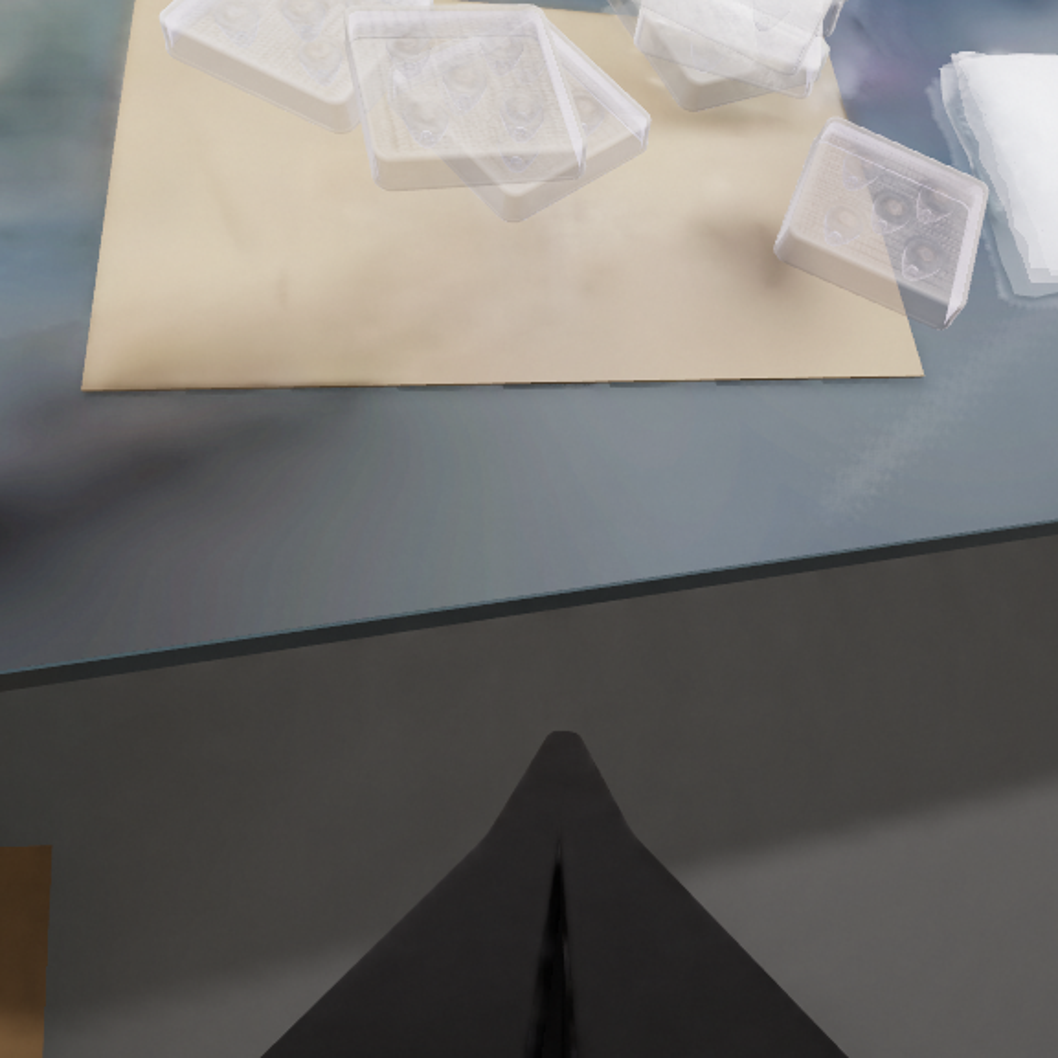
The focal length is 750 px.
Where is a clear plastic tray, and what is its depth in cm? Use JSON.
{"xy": [454, 127], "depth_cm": 34.4}
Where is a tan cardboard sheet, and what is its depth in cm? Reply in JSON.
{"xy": [237, 276], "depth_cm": 33.5}
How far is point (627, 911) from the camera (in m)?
0.062
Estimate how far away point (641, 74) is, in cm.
43.0
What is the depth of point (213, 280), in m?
0.332
